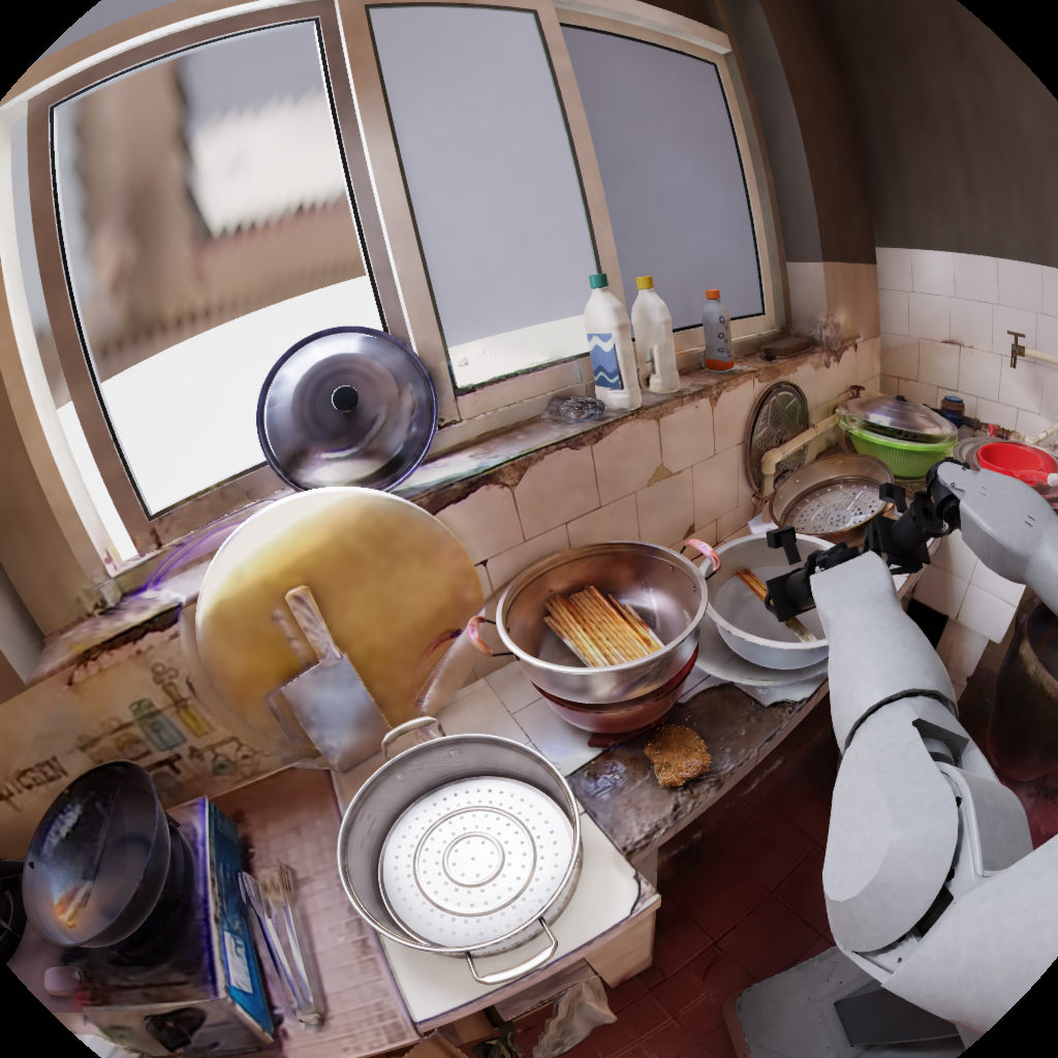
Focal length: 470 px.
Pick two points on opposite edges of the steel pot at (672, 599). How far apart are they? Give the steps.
Actual size ≈ 30.2 cm
Edge pixels: (468, 623), (701, 620)
Apparent size = √((701 − 468)² + (623 − 620)²) = 233 px
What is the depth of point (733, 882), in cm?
92.0
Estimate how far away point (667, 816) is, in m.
0.505
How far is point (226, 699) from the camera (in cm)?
54.8
